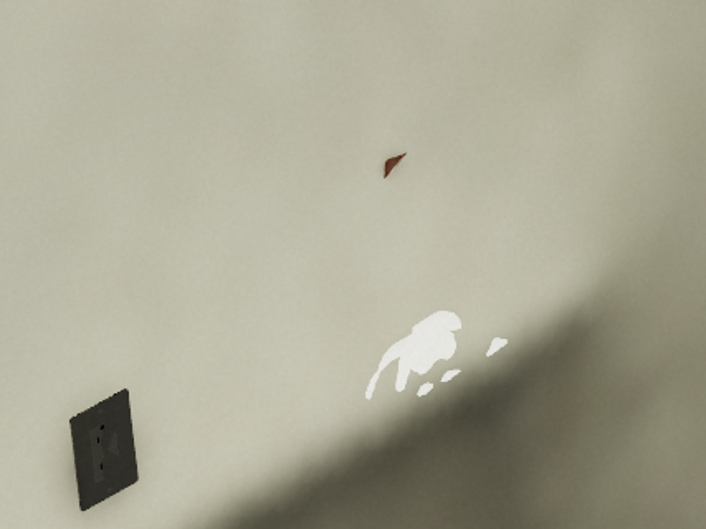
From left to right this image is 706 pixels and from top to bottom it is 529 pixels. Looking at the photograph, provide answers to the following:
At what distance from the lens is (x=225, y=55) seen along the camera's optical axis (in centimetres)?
338.1

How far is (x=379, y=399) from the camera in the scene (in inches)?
146.49

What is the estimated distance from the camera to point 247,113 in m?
3.43

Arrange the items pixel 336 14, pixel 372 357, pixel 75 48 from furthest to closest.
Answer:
1. pixel 372 357
2. pixel 336 14
3. pixel 75 48

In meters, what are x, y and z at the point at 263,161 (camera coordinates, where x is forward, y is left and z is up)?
(3.470, 0.091, 0.105)

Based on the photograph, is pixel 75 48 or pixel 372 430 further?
pixel 372 430

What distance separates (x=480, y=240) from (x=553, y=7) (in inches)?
10.62

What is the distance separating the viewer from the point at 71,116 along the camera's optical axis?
3.28 metres

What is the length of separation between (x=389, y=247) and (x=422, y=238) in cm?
4.8

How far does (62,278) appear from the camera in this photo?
10.971 ft

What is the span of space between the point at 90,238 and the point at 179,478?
0.33 metres

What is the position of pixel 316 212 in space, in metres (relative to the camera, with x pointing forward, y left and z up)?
(3.548, 0.038, 0.054)

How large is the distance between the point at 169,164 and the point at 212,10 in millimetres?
161

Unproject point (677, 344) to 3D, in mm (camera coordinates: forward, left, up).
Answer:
(4039, -385, -95)

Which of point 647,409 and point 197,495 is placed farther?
point 647,409

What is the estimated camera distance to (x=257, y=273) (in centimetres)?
352.3

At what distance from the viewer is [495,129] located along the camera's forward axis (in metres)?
3.69

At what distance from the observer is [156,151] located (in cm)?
336.6

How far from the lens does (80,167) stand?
3.31 m

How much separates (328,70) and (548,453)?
2.221 ft

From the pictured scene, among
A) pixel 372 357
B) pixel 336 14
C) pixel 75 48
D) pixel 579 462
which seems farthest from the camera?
pixel 579 462

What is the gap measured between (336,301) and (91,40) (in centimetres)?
49.9

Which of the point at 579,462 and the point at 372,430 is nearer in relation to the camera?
the point at 372,430
